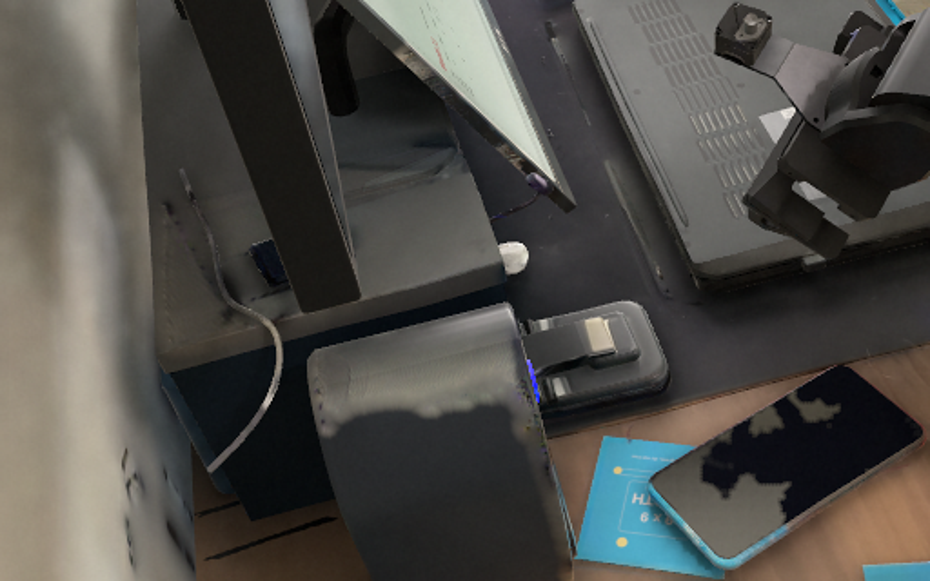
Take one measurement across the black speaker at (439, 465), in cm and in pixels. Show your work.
Actual size ≈ 11.0 cm
Opposite edges: (334, 492), (546, 439)
Size in pixels = √((546 - 334)² + (492 - 439)²) = 219 px
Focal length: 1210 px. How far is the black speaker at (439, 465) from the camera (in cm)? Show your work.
Depth = focal length · actual size / size in pixels = 1210 · 11.0 / 219 = 60.8 cm
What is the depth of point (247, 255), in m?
0.71
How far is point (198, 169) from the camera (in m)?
0.78
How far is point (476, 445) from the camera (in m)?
0.61
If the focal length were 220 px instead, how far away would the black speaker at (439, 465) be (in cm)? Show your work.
Depth = focal length · actual size / size in pixels = 220 · 11.0 / 219 = 11.1 cm
